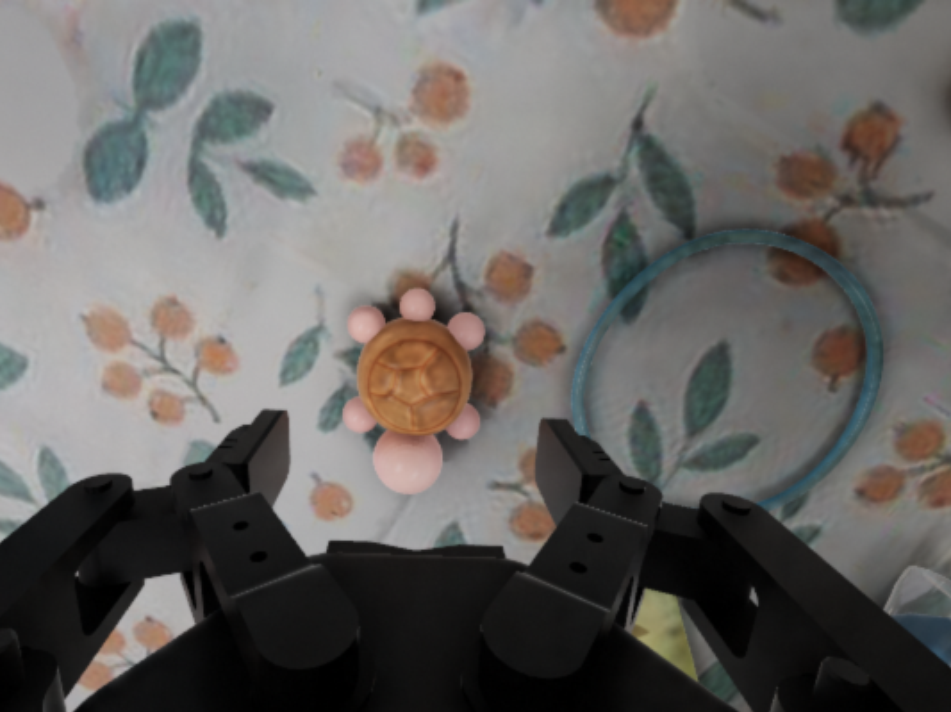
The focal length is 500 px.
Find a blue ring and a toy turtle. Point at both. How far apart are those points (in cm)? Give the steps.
Blue ring: pixel (587, 352), depth ≈ 21.5 cm
Toy turtle: pixel (414, 388), depth ≈ 19.6 cm
Difference across the image ≈ 7.7 cm
Depth difference = 21.5 - 19.6 = 1.9 cm
Straight-line distance = √(difference across the image² + depth difference²) = √(7.7² + 1.9²) = 7.9 cm
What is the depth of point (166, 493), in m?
0.108
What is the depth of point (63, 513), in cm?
9.1
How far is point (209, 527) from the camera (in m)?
0.080
